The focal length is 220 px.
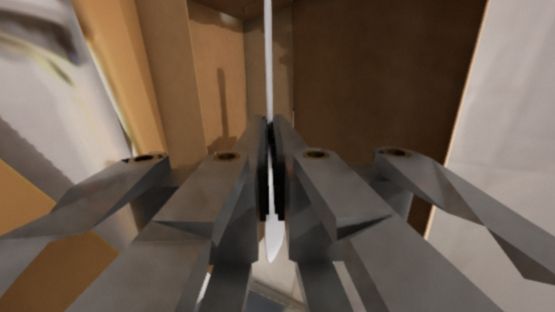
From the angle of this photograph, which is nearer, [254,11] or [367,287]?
[367,287]

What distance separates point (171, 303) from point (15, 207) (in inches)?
4.39

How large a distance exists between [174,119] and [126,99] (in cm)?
3.2

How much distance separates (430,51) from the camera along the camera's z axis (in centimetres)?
12.7

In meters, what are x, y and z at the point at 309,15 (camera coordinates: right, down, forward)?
(0.024, -0.106, 0.174)

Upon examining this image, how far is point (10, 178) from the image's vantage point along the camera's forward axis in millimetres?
79

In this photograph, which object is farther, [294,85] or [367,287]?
[294,85]

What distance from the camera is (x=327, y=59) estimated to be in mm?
172

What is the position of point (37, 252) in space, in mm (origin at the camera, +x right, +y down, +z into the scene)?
(-27, 11, 24)

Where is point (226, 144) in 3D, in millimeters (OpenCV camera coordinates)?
(-45, -9, 191)

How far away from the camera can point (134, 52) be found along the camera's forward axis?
0.359 feet

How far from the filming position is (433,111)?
0.436ft

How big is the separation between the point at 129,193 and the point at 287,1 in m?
0.185

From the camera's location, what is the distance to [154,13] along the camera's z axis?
101 millimetres

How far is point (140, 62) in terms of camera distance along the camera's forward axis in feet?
0.368

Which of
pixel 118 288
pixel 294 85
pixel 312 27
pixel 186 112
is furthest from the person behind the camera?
pixel 294 85

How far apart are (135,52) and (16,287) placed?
0.366 ft

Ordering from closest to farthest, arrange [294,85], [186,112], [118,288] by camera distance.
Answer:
[118,288] → [186,112] → [294,85]

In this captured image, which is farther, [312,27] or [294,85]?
[294,85]

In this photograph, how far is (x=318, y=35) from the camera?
0.172m

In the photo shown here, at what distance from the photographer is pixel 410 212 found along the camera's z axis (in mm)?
158

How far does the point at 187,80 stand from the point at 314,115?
11.8cm

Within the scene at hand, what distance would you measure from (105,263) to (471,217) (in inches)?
5.96
